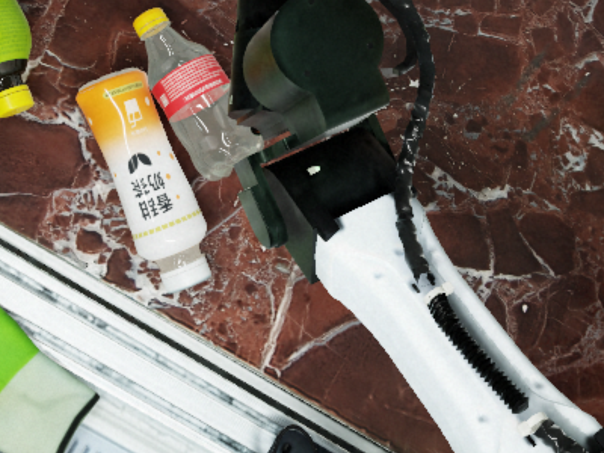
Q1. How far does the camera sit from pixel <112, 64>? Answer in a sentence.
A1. Relative to the camera, pixel <112, 64> sits at a depth of 82.7 cm.

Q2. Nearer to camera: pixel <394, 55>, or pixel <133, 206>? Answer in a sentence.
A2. Checking pixel <394, 55> against pixel <133, 206>, the one with less depth is pixel <133, 206>.

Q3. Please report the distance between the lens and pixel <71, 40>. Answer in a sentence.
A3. The distance from the camera to pixel <71, 40> is 81.8 cm.

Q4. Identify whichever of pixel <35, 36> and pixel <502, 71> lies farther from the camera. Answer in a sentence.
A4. Measured from the camera, the farther of pixel <35, 36> and pixel <502, 71> is pixel <502, 71>.

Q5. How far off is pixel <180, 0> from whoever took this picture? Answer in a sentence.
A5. In camera coordinates, pixel <180, 0> has a depth of 84.8 cm.

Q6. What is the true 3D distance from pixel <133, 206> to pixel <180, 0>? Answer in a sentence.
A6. The segment joining pixel <133, 206> and pixel <180, 0> has a length of 20.0 cm.

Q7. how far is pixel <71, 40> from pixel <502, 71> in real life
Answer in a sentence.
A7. The distance of pixel <502, 71> from pixel <71, 40> is about 41.9 cm.

